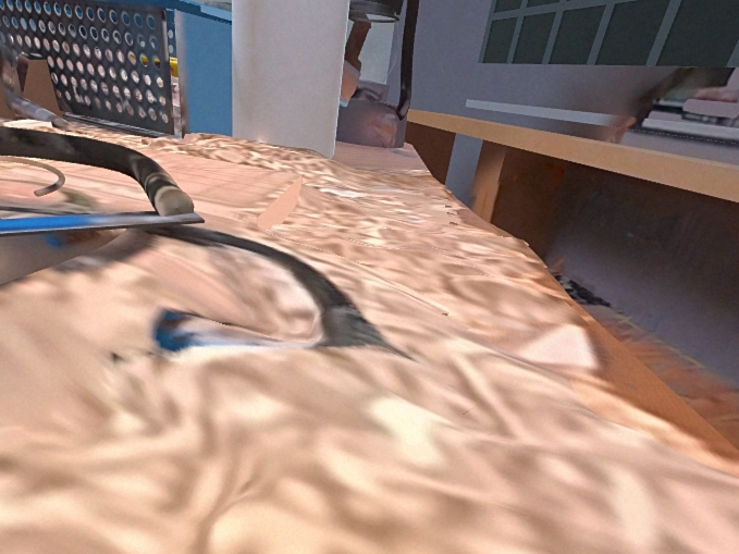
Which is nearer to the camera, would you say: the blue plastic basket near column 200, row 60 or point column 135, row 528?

Point column 135, row 528

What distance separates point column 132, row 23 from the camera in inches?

17 inches

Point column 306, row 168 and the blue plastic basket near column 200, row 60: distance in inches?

7 inches

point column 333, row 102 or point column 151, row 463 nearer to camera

Point column 151, row 463

